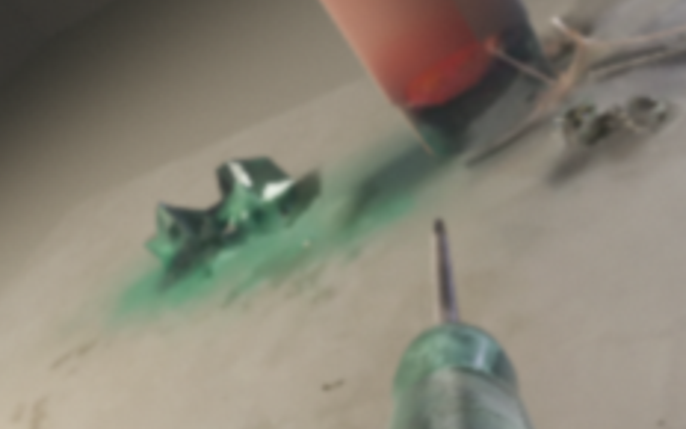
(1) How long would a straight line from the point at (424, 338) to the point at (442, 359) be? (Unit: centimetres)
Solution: 1.1 centimetres.
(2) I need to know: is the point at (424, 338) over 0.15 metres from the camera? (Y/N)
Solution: Y.
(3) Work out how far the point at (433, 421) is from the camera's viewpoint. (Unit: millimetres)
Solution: 184 millimetres.
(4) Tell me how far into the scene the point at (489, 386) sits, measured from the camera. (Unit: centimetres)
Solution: 20.5 centimetres.
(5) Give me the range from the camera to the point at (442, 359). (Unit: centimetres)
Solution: 23.9 centimetres.
